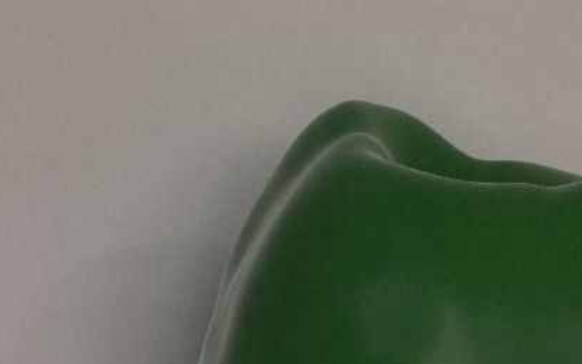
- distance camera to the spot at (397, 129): 36.7 centimetres
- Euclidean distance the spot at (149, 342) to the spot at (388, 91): 5.9 centimetres
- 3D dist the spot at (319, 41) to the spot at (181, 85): 2.4 centimetres
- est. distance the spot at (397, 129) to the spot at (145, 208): 6.6 centimetres
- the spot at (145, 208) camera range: 41.9 centimetres
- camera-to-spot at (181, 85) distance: 42.6 centimetres
